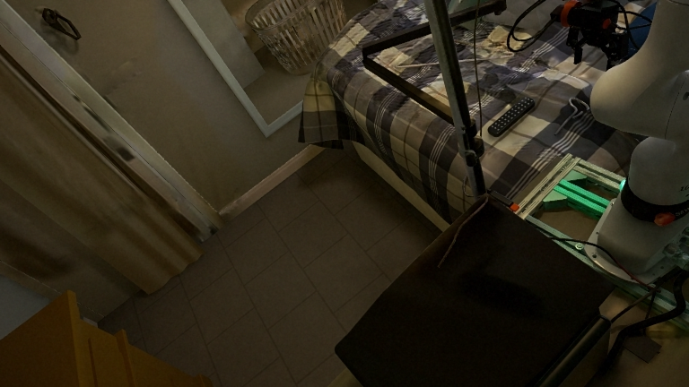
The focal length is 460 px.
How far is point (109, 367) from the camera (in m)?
1.494
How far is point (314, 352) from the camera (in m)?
2.014
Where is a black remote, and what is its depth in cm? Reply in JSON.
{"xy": [523, 108], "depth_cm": 140.0}
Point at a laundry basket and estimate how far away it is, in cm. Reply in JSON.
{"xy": [310, 38], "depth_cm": 255.4}
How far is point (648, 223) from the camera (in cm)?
86.6
